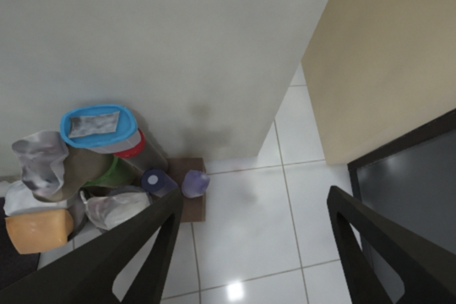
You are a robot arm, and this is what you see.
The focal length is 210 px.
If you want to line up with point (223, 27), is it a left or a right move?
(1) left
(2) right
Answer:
1
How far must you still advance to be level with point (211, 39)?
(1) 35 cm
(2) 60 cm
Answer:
1
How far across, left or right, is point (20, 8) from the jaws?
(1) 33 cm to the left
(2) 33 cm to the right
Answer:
1
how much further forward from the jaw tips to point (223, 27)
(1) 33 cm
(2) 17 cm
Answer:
1
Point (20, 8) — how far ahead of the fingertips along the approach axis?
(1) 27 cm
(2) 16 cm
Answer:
1
